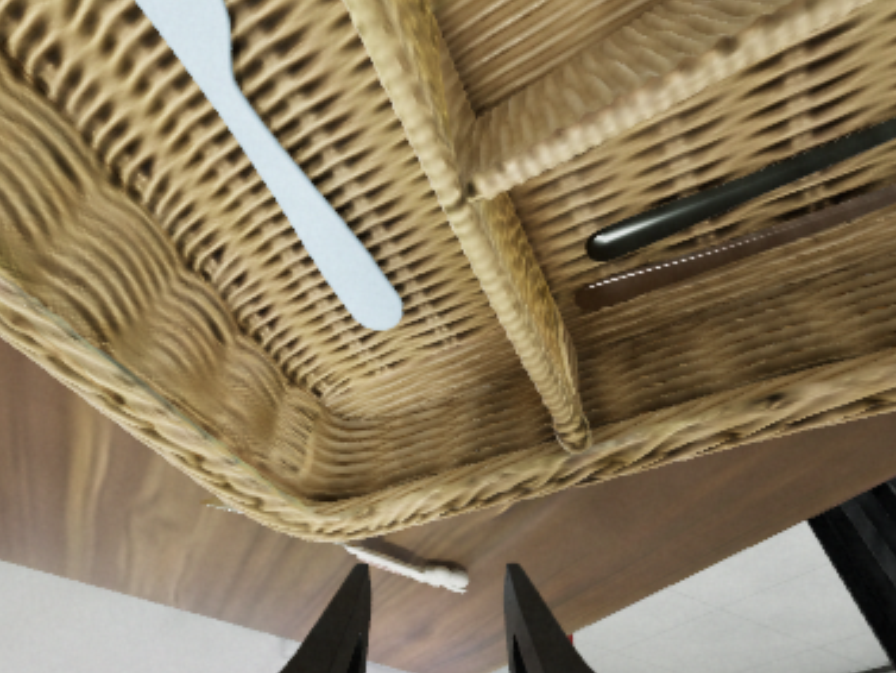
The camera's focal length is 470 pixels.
Aiming the tool tip at the light blue knife at (x=193, y=20) without moving forward requires seven centimetres left and thirteen centimetres up.
The end effector points straight at the point at (x=868, y=58) after shifting eleven centimetres right and twelve centimetres up.
The side-to-side move that centers the gripper on the point at (x=243, y=269) is seven centimetres left.
